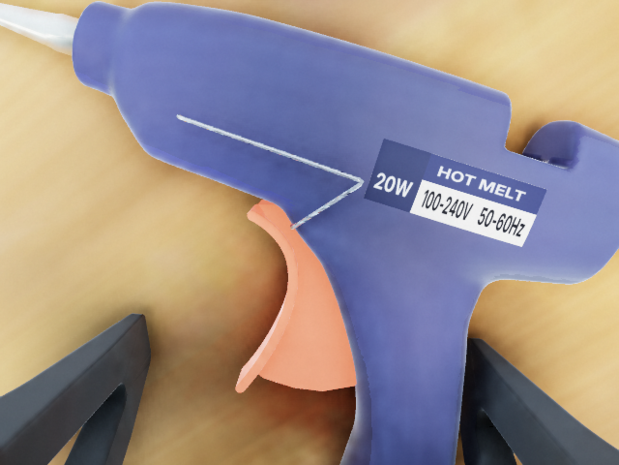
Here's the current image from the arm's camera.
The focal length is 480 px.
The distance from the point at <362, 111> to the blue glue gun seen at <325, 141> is 0.7 centimeters.
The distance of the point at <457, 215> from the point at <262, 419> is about 7.0 centimeters.
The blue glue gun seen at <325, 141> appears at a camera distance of 7.7 centimeters.
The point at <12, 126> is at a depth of 10.3 centimeters.
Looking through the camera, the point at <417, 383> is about 8.8 centimeters away.
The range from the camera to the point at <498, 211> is 7.9 centimeters.
